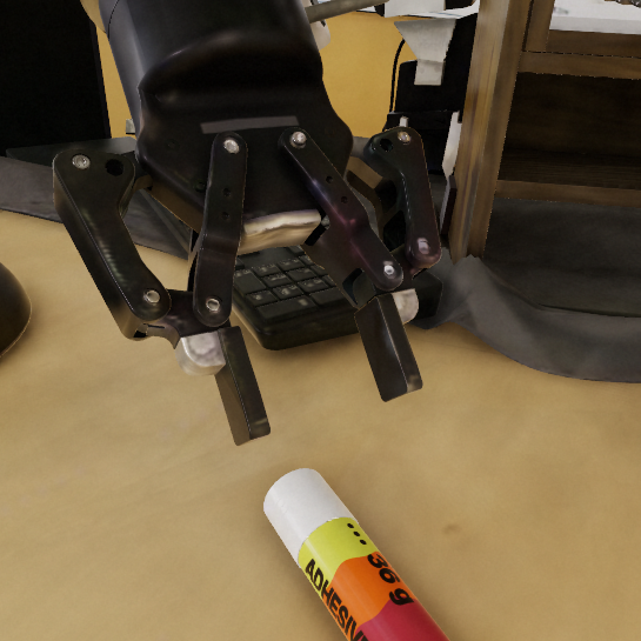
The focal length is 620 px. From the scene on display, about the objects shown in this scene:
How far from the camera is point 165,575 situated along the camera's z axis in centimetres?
24.4

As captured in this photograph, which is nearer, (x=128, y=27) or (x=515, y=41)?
(x=128, y=27)

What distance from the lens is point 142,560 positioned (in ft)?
0.821

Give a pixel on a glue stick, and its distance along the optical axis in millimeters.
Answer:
(329, 560), 222 millimeters

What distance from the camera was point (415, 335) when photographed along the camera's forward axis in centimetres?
42.1

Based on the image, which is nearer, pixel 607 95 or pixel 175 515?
pixel 175 515

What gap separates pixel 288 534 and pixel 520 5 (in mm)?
326

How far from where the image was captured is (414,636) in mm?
192

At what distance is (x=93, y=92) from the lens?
81.6 cm

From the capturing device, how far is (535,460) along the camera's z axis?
0.312 metres

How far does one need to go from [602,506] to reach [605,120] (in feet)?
1.058

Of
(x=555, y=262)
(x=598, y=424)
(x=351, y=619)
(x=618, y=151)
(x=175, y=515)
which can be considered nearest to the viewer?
(x=351, y=619)

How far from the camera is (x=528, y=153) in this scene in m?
0.488

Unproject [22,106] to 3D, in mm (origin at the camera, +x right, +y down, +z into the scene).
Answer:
(-366, -262, 782)

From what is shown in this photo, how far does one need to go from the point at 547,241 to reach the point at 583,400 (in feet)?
0.760

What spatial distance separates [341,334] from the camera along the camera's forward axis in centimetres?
40.4

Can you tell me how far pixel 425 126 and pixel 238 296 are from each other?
0.313 metres

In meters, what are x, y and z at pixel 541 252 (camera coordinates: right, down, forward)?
(0.195, -0.059, 0.543)
